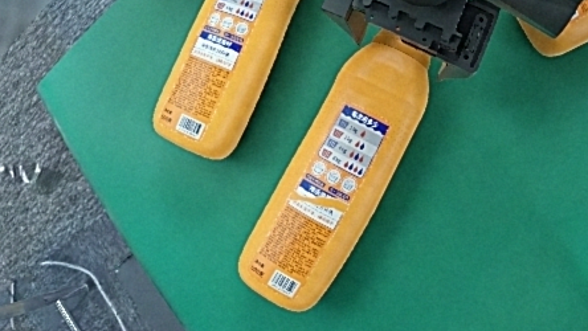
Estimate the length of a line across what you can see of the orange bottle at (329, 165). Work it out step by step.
Actual size ≈ 8.3 cm
Endpoints: (297, 148), (382, 194)
Size in pixels = √((382 − 297)² + (194 − 148)²) = 97 px
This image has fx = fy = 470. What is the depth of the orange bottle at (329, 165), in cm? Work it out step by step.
Distance from the camera = focal length × actual size / size in pixels = 470 × 8.3 / 97 = 40.2 cm
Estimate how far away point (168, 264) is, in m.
0.49
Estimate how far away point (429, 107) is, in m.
0.41
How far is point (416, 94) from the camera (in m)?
0.36
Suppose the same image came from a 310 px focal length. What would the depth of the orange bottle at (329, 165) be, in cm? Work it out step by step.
Distance from the camera = focal length × actual size / size in pixels = 310 × 8.3 / 97 = 26.5 cm
